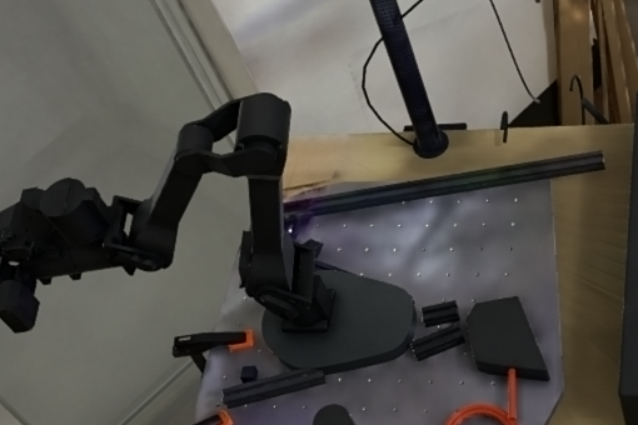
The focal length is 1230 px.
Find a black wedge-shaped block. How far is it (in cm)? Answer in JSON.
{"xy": [499, 335], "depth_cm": 152.1}
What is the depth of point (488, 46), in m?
2.485
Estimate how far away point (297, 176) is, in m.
1.816
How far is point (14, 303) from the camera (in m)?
1.453
